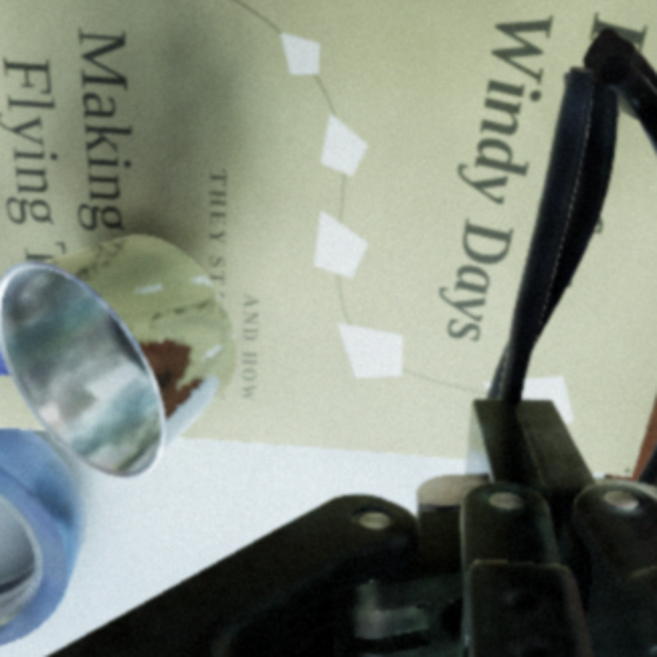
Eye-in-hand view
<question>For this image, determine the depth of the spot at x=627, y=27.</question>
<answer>20.9 cm</answer>
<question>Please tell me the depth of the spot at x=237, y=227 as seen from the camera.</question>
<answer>23.3 cm</answer>
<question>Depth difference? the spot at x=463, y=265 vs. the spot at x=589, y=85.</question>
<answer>9.8 cm</answer>
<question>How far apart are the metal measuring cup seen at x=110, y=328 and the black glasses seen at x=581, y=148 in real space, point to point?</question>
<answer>14.4 cm</answer>
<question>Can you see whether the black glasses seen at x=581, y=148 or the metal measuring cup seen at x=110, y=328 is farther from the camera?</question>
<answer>The metal measuring cup</answer>
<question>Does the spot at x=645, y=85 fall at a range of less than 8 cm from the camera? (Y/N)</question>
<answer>N</answer>
